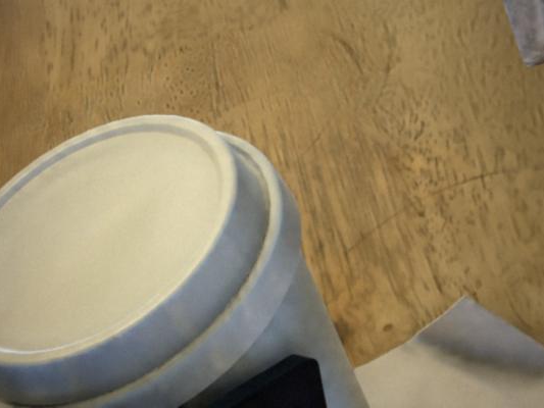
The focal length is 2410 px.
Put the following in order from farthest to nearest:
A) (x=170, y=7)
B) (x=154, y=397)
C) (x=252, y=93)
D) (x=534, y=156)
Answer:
1. (x=170, y=7)
2. (x=252, y=93)
3. (x=534, y=156)
4. (x=154, y=397)

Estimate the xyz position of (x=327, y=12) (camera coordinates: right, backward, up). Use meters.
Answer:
(0.019, -0.835, 0.066)

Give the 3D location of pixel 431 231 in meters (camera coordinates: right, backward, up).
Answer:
(0.048, -0.729, -0.008)

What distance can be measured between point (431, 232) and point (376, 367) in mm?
55

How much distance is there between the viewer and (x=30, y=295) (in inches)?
21.66

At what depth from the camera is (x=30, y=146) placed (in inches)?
33.87

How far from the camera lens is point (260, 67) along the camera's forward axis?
2.722ft

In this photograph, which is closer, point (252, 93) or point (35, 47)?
point (252, 93)

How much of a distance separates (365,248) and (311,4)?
135mm

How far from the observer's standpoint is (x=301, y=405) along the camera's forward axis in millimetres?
547

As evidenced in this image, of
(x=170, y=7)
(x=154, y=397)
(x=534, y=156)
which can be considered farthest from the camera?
(x=170, y=7)

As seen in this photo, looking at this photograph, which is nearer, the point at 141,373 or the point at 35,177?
the point at 141,373

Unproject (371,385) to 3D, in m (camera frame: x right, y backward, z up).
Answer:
(0.028, -0.690, -0.052)

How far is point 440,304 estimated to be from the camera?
0.704 meters

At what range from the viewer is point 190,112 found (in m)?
0.830

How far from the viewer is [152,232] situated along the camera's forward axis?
546 mm

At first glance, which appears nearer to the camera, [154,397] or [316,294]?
[154,397]

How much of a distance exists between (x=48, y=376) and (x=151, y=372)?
0.92 inches

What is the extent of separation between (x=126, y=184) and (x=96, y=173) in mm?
11

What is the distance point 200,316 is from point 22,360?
0.133 feet

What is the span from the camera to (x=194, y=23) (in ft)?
2.847

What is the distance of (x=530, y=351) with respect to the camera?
2.166ft

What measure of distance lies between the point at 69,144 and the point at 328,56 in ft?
0.808
